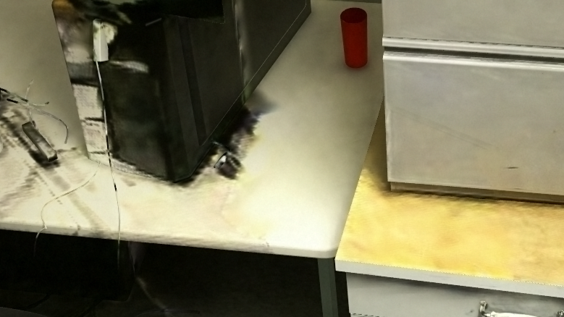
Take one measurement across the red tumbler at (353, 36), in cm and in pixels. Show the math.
Real size ≈ 12.9 cm
Edges: (353, 7), (355, 67)
Size in pixels = √((355 - 353)² + (67 - 7)²) = 60 px
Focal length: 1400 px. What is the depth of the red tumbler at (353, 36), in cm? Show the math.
Distance = focal length · real size / size in pixels = 1400 · 12.9 / 60 = 301.0 cm
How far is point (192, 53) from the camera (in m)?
2.615
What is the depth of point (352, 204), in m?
2.428
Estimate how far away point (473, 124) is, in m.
2.270
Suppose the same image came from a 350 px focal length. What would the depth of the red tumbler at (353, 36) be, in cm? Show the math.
Distance = focal length · real size / size in pixels = 350 · 12.9 / 60 = 75.2 cm
